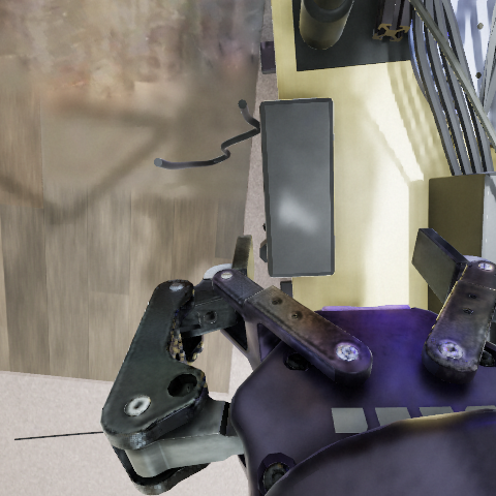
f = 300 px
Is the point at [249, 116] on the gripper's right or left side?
Left.

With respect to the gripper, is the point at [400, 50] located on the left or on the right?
Right.

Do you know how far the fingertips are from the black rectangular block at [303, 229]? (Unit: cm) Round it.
About 10 cm.

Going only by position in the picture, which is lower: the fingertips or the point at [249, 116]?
The fingertips.

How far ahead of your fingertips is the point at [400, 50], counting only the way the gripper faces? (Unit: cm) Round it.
About 17 cm.

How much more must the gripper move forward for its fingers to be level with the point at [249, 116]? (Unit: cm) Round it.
About 23 cm.

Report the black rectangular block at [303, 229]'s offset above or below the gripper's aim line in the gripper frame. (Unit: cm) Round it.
Down: 3 cm.

